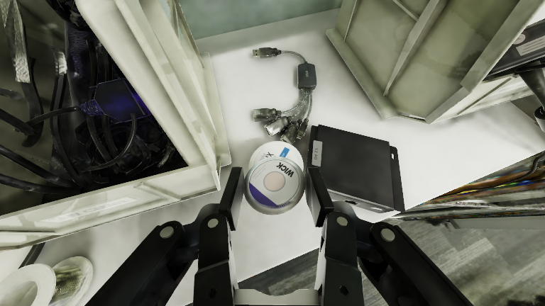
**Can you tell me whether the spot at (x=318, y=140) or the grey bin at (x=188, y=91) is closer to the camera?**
The grey bin at (x=188, y=91).

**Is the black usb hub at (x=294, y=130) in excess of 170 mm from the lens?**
Yep.

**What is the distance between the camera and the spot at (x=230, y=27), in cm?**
32.3 cm.

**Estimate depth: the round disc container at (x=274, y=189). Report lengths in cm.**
11.3 cm.

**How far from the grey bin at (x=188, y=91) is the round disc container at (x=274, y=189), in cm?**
12.1 cm.

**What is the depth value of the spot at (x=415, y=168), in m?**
0.203 m.

